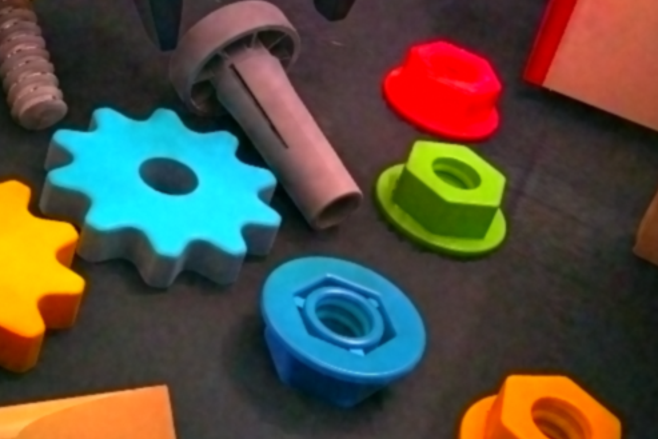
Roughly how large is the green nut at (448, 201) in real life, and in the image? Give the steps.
True span ≈ 3.4 cm
Endpoints: (401, 164), (501, 242)
Span in pixels = √((501 - 401)² + (242 - 164)²) = 127 px
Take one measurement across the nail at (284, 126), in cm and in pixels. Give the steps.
True span ≈ 5.9 cm
Endpoints: (203, 18), (350, 215)
Span in pixels = √((350 - 203)² + (215 - 18)²) = 246 px
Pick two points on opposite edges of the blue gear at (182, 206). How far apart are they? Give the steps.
True span ≈ 5.4 cm
Endpoints: (46, 154), (273, 241)
Span in pixels = √((273 - 46)² + (241 - 154)²) = 243 px
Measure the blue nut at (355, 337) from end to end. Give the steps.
True span ≈ 3.3 cm
Endpoints: (260, 300), (417, 362)
Span in pixels = √((417 - 260)² + (362 - 300)²) = 169 px
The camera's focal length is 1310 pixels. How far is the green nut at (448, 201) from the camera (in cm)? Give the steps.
Distance from the camera = focal length · true span / span in pixels = 1310 · 3.4 / 127 = 35.1 cm
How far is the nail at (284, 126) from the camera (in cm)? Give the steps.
Distance from the camera = focal length · true span / span in pixels = 1310 · 5.9 / 246 = 31.4 cm
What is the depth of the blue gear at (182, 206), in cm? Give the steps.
Distance from the camera = focal length · true span / span in pixels = 1310 · 5.4 / 243 = 29.1 cm
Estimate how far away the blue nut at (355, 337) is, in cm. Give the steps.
Distance from the camera = focal length · true span / span in pixels = 1310 · 3.3 / 169 = 25.6 cm
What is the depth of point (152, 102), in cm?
33.3
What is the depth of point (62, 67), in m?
0.333
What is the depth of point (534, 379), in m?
0.265
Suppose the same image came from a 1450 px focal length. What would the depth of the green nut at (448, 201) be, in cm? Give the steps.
Distance from the camera = focal length · true span / span in pixels = 1450 · 3.4 / 127 = 38.8 cm
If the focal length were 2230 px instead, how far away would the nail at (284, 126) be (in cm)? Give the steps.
Distance from the camera = focal length · true span / span in pixels = 2230 · 5.9 / 246 = 53.5 cm
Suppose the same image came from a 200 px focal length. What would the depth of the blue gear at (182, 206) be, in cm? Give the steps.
Distance from the camera = focal length · true span / span in pixels = 200 · 5.4 / 243 = 4.4 cm
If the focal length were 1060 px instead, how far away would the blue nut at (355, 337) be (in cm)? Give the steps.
Distance from the camera = focal length · true span / span in pixels = 1060 · 3.3 / 169 = 20.7 cm
